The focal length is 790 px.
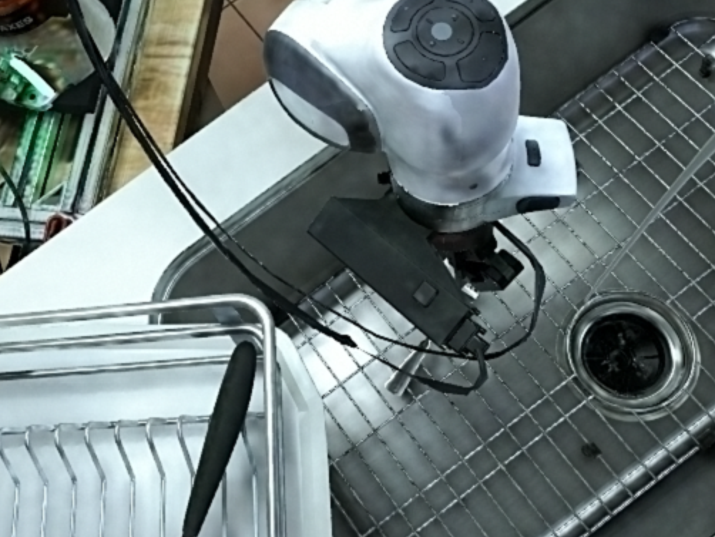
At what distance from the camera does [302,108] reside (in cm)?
52.6

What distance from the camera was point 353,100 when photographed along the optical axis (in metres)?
0.489

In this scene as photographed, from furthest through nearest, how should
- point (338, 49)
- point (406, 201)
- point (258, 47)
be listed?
point (258, 47) > point (406, 201) > point (338, 49)

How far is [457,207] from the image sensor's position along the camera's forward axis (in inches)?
21.64

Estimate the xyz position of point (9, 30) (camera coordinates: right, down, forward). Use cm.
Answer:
(-37.0, -25.3, 80.5)

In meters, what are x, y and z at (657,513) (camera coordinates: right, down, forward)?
(0.265, 0.217, 0.749)

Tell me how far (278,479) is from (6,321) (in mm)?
220

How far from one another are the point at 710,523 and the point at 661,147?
16.53 inches

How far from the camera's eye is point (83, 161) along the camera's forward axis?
901 mm

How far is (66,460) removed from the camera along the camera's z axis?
587mm

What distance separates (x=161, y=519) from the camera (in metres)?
0.585

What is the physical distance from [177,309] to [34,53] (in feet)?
1.558

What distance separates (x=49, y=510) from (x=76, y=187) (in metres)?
0.401

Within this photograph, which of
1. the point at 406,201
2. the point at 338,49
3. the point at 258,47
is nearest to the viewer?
the point at 338,49

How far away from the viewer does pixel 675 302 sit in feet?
2.760

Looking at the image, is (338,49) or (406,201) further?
(406,201)

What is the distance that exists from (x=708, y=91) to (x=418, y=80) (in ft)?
1.917

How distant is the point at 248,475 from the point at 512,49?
1.211 feet

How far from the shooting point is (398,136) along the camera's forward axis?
489 mm

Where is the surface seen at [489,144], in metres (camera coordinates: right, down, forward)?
(0.079, -0.075, 0.487)

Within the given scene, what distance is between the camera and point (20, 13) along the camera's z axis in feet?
2.584

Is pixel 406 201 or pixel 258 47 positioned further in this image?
pixel 258 47
